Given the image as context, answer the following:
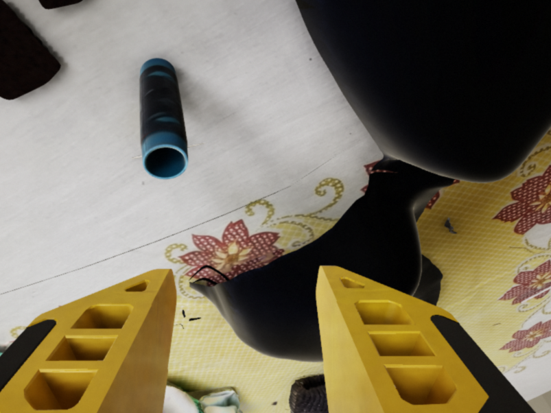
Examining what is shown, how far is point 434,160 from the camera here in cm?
15.9

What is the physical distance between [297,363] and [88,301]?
34.4 cm

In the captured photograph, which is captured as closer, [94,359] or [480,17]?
[94,359]

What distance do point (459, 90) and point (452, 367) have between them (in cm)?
8.7

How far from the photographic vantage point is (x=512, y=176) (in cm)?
28.7

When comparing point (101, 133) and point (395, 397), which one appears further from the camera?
point (101, 133)

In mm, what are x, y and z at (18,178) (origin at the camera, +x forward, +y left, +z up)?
(201, 121, 13)

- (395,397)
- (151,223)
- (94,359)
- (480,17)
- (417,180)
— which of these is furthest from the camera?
(151,223)

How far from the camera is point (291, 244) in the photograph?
285 mm

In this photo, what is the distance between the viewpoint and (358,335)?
94 millimetres

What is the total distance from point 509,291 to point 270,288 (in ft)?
0.930

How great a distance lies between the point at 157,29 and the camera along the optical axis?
168 millimetres

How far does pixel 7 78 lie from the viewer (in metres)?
0.164

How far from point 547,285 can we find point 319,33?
1.248ft

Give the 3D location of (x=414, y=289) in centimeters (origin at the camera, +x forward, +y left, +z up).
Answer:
(20.8, -6.4, -3.9)

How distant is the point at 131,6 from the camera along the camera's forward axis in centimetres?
16.0

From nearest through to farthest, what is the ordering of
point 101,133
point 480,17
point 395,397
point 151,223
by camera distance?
1. point 395,397
2. point 480,17
3. point 101,133
4. point 151,223

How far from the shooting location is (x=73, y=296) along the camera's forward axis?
10.71 inches

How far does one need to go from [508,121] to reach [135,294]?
126mm

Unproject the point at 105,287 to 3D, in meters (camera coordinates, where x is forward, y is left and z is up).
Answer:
(0.273, 0.107, -0.051)

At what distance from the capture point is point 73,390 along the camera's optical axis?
8.6cm

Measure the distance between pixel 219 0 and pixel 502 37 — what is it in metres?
0.099

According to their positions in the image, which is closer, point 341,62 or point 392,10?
point 392,10
